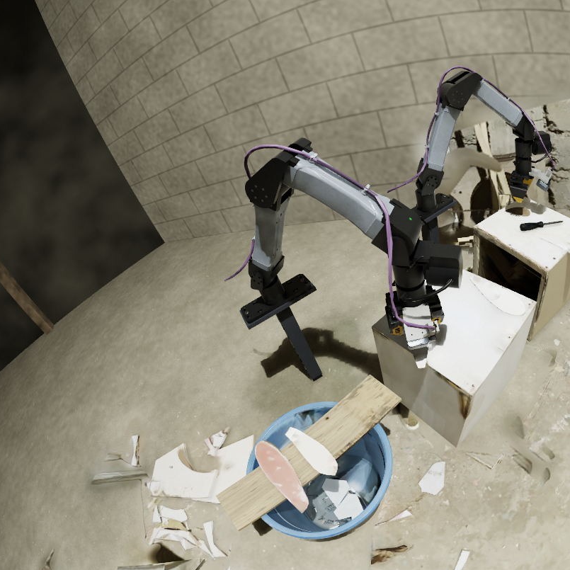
> Going by depth from the camera, is the white paddle-shaped cutout at 314,448 the nearer one relative to the surface at 333,508? Write 1 for yes and 0 for no.
1
> In this picture, how far from the camera is the surface at 534,238? Report lengths in centimeters.
Around 74.6 cm.
> Work out whether the surface at 294,278 or the brown wooden plank at 352,419 is the more distant one.
The surface at 294,278.
> Which is further off, the surface at 162,476 or the surface at 272,261?
The surface at 162,476.
> Taking 50 cm as the threshold, is the surface at 363,449 beyond it from the camera? Write 1 for yes and 0 for no.
1
> Estimate the distance between the camera and the surface at 506,267. Report lengths in centimeters.
Around 105.0 cm.
